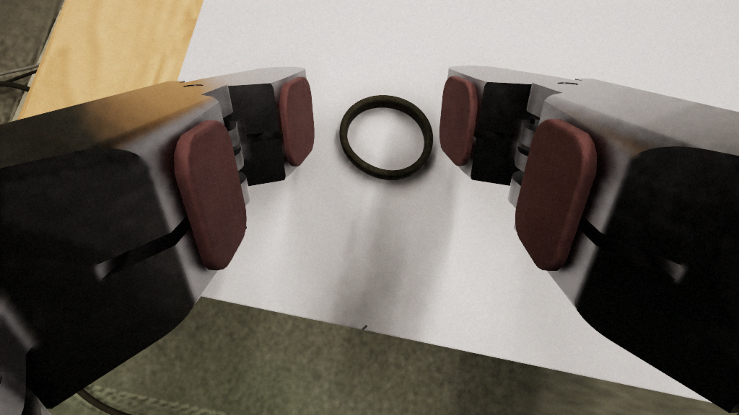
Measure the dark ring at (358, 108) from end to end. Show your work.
True size ~ 4.6 cm
Opposite edges: (340, 137), (432, 137)
Apparent size = 432 - 340 = 92 px
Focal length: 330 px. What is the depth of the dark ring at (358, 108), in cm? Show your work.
Depth = focal length * true size / apparent size = 330 * 4.6 / 92 = 16.5 cm
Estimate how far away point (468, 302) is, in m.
0.161
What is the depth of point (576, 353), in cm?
15.8
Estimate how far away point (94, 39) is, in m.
0.201
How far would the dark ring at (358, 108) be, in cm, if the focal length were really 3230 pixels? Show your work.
Depth = focal length * true size / apparent size = 3230 * 4.6 / 92 = 161.5 cm
